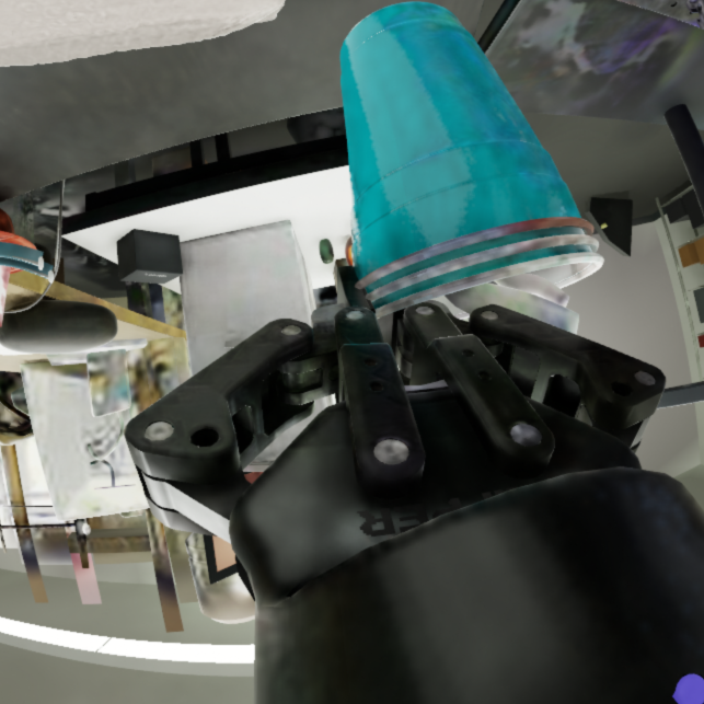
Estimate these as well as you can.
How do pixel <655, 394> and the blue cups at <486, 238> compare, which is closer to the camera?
pixel <655, 394>
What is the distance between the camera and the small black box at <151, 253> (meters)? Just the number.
0.692
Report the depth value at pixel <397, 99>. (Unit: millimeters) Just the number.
142
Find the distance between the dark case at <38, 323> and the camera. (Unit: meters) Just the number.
0.549
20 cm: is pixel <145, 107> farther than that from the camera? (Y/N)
Y
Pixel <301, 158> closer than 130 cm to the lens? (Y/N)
Y
